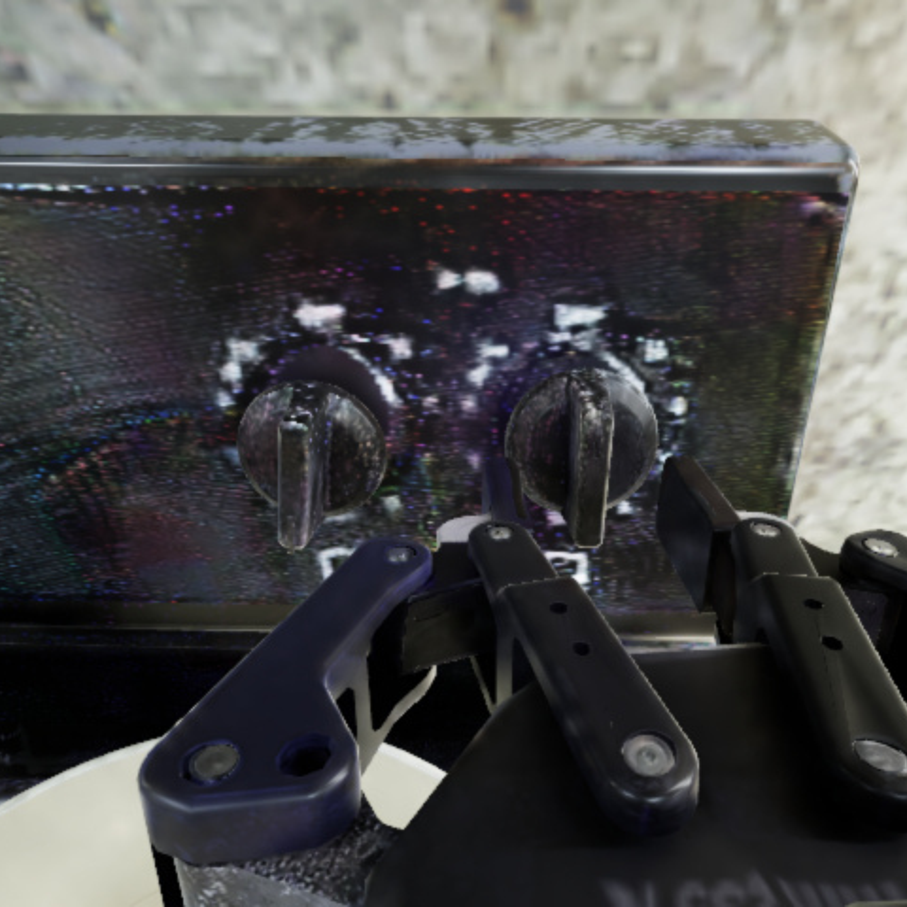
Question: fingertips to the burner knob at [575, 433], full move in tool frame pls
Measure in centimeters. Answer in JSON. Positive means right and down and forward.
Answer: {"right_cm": -0.2, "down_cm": -1.2, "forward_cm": 0.8}

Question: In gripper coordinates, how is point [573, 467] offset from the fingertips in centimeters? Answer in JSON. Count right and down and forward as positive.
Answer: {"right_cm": -0.2, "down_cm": -0.3, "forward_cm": 0.9}

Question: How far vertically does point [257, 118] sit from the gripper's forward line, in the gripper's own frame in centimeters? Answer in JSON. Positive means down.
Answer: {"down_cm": -8.9}

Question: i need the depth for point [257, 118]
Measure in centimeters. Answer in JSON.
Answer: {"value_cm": 19.6}

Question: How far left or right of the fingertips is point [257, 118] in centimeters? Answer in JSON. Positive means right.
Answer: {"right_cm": -8.8}

